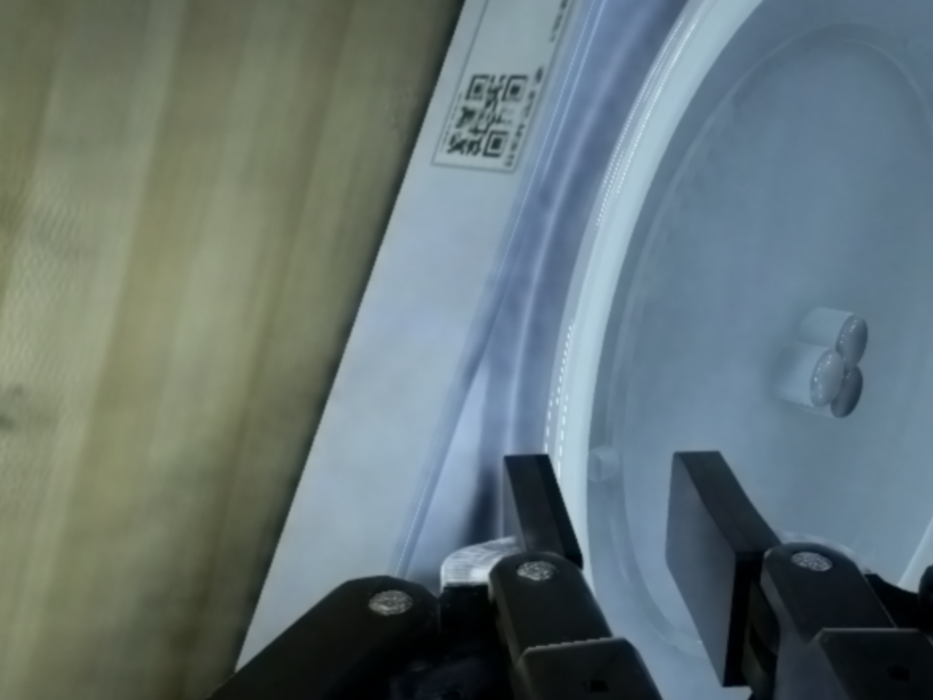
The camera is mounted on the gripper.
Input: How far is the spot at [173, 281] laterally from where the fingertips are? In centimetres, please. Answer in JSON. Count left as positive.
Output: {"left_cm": 7.6}
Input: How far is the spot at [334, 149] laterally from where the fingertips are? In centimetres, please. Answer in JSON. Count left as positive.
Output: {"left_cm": 4.7}
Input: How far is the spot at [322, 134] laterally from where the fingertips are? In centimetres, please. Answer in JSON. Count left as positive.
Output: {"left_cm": 4.9}
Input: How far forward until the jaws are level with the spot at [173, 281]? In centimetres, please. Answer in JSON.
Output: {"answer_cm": 2.9}
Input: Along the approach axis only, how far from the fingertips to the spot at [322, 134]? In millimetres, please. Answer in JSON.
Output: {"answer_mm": 52}
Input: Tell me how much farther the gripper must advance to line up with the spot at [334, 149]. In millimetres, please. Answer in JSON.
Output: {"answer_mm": 53}
